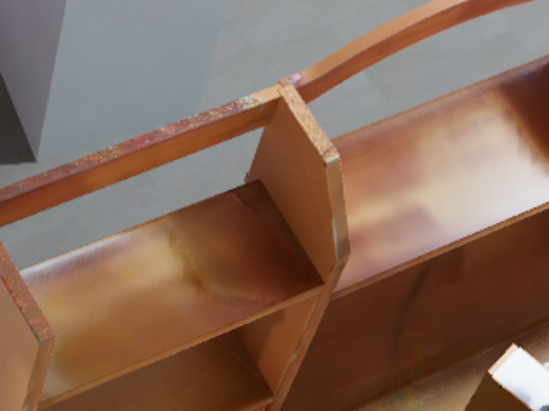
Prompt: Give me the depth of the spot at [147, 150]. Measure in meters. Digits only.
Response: 1.75

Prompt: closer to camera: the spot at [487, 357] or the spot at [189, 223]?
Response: spot at [189, 223]

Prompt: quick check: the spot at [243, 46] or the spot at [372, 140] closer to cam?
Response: spot at [372, 140]

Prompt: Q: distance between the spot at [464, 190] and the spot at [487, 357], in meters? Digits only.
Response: 0.28

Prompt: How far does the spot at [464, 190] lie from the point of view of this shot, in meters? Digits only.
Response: 1.96

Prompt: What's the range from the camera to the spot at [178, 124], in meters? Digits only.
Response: 1.76

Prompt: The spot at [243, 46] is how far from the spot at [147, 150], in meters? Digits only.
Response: 1.56

